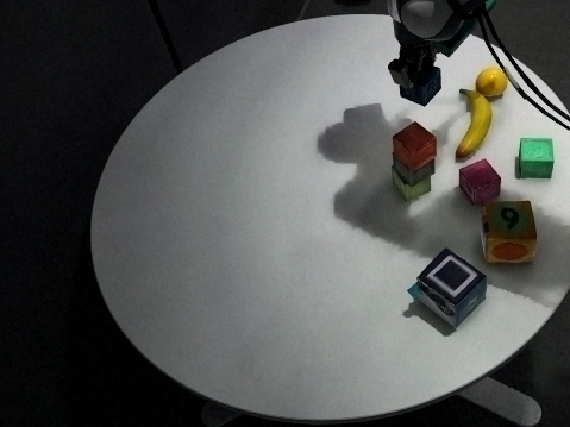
Prompt: Could you tell me whether the orange cube at (414, 136) would fit into a gap 0.1 metres wide?
[A] Yes [B] No
Response: [A] Yes

